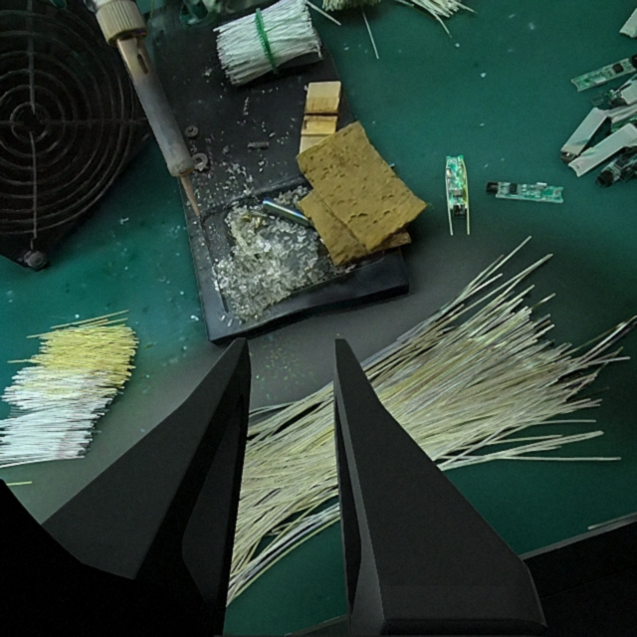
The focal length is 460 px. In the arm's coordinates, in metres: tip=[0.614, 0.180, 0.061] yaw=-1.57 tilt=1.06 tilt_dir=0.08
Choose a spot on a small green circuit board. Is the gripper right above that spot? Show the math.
Small green circuit board: pixel (586, 84)
Going straight down, the gripper lands at: (328, 396)
Offset right in the picture ~ 0.138 m
Offset up in the picture ~ 0.162 m
Picture right, in the arm's axes = (cos(yaw), sin(yaw)) = (cos(-1.57), sin(-1.57)) = (0.001, -1.000)
Picture up, in the arm's axes = (-sin(yaw), cos(yaw)) = (1.000, 0.001)
Move = offset right * picture right + offset up * picture up = 0.138 * (0.001, -1.000) + 0.162 * (1.000, 0.001) = (0.162, -0.138) m
Goal = tip + move = (0.614, 0.180) + (0.162, -0.138) = (0.776, 0.042) m
Distance to move = sqrt(0.162**2 + (-0.138)**2) = 0.213 m
Lined up (within 0.02 m)? 0.213 >= 0.02, so no
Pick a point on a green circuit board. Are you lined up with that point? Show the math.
Green circuit board: pixel (502, 189)
Going straight down, the gripper lands at: (328, 396)
Offset right in the picture ~ 0.089 m
Offset up in the picture ~ 0.103 m
Picture right, in the arm's axes = (cos(yaw), sin(yaw)) = (cos(-1.57), sin(-1.57)) = (0.001, -1.000)
Picture up, in the arm's axes = (-sin(yaw), cos(yaw)) = (1.000, 0.001)
Move = offset right * picture right + offset up * picture up = 0.089 * (0.001, -1.000) + 0.103 * (1.000, 0.001) = (0.103, -0.089) m
Goal = tip + move = (0.614, 0.180) + (0.103, -0.089) = (0.717, 0.091) m
Distance to move = sqrt(0.103**2 + (-0.089)**2) = 0.136 m
Lined up (within 0.02 m)? 0.136 >= 0.02, so no
